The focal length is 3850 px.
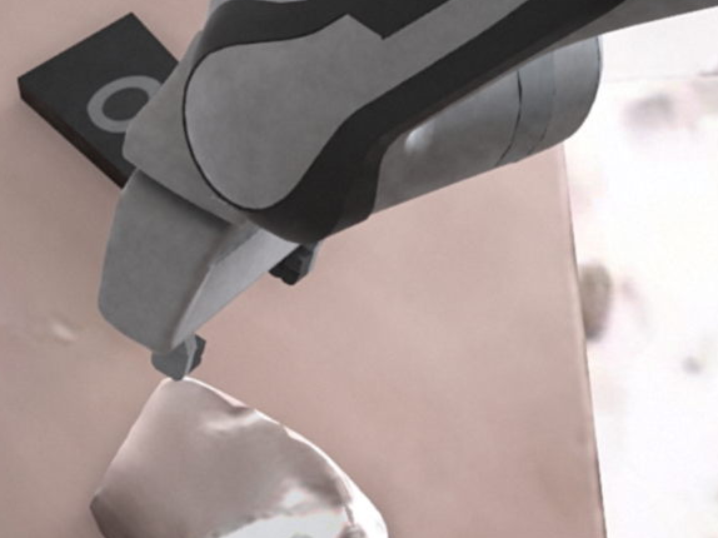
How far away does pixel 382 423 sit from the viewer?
1.830 meters

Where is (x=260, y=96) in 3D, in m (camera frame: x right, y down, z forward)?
(-0.038, -0.066, 1.476)

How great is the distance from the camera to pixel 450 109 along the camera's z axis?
1.505 m

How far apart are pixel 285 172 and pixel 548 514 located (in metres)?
0.377

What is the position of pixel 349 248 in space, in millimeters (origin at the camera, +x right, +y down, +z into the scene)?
(-5, -10, 1875)

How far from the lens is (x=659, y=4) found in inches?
54.33

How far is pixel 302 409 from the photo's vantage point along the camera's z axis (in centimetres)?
183.4

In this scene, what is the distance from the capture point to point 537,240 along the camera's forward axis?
6.153 ft

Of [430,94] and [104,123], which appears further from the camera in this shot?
[104,123]

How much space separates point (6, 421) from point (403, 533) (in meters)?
0.198

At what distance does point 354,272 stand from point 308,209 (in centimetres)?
38.1

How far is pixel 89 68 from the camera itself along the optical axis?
1904 millimetres

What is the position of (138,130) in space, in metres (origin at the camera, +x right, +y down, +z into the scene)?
(-0.092, -0.058, 1.611)

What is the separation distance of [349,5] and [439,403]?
42.5 centimetres

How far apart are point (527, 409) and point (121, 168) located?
0.760 feet

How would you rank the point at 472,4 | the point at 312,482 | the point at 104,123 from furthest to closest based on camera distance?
1. the point at 104,123
2. the point at 312,482
3. the point at 472,4

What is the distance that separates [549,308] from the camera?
185.8 cm

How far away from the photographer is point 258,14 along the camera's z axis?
148.4 cm

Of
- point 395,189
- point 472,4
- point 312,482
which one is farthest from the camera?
point 312,482

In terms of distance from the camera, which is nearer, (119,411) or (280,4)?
(280,4)

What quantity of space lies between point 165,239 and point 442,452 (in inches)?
10.12

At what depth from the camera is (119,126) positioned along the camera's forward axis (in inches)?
74.32

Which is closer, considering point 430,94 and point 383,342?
point 430,94
